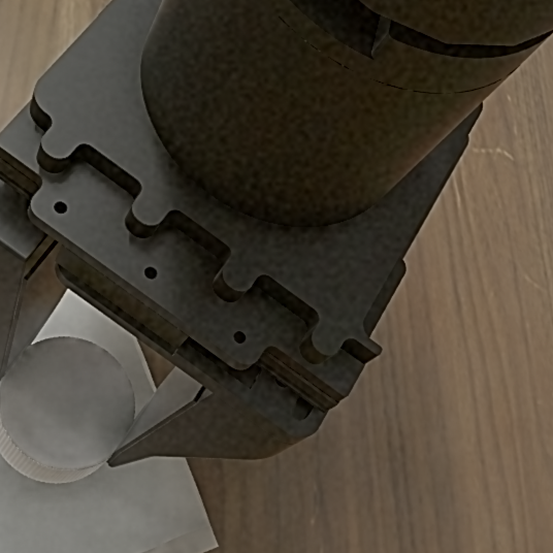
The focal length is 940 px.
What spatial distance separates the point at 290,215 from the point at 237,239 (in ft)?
0.035

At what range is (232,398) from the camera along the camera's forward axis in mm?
180

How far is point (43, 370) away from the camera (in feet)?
0.795

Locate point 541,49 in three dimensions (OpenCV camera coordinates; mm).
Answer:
(120, -103, 445)

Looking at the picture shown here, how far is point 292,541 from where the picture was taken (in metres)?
0.304

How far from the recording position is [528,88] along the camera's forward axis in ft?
1.415

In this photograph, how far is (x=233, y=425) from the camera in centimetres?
18.9

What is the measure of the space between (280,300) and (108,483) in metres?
0.135

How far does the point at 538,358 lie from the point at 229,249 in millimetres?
234

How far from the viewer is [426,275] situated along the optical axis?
14.50 inches

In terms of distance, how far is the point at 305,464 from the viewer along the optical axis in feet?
1.040

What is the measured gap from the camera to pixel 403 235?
18.7 centimetres

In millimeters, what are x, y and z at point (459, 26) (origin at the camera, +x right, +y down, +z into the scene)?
(24, -33, 127)

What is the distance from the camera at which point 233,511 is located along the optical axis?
30.0cm

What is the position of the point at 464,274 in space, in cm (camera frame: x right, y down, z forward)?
(7.3, 0.0, 37.6)
